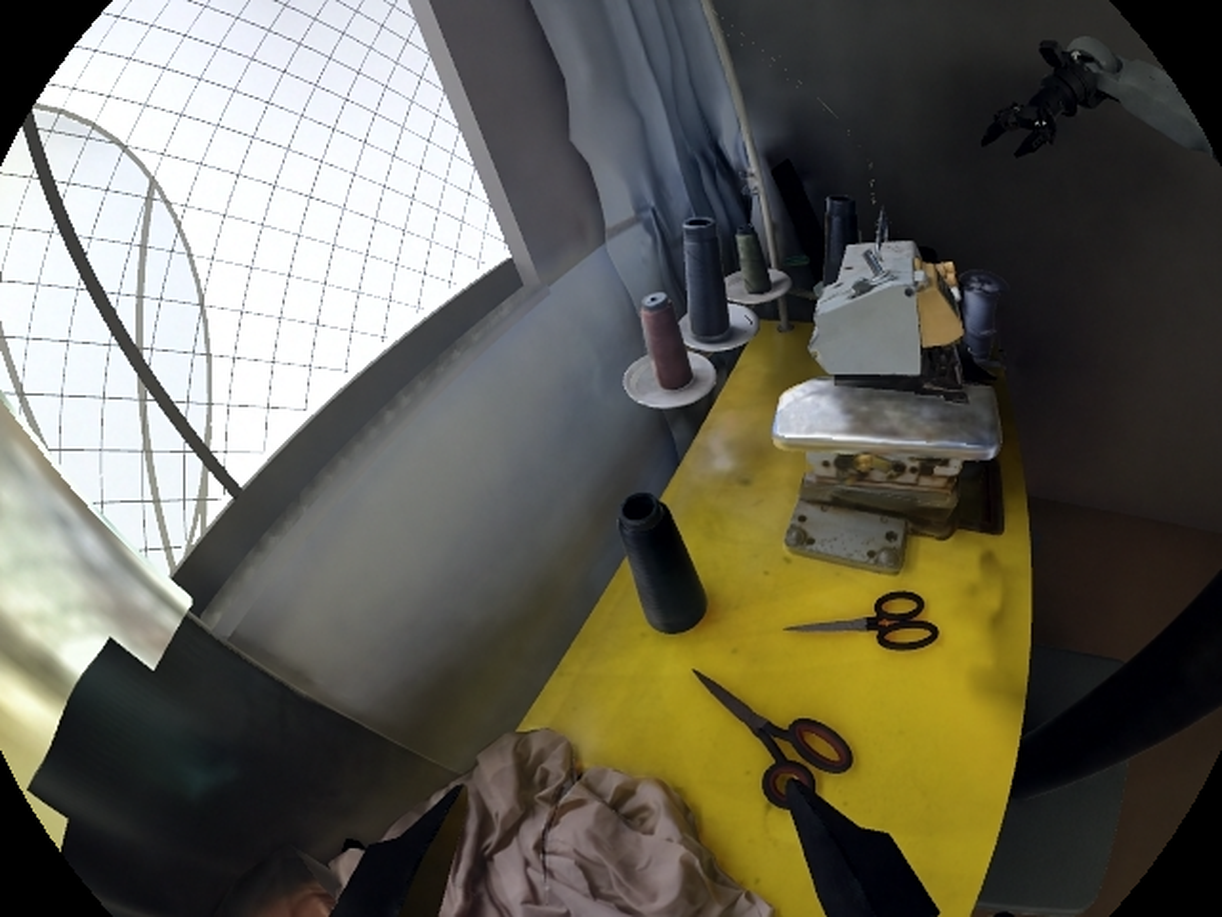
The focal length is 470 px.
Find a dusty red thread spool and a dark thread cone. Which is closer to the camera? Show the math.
Dusty red thread spool: pixel (653, 323), depth ≈ 53.8 cm
Dark thread cone: pixel (659, 587), depth ≈ 42.8 cm
Comparison: 42.8 < 53.8
Closer: dark thread cone
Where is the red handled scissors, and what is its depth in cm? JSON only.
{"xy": [829, 736], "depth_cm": 33.8}
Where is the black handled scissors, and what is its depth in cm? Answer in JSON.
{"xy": [884, 642], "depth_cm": 38.5}
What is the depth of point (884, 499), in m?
0.466
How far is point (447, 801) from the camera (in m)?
0.090
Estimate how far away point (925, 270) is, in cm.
33.5
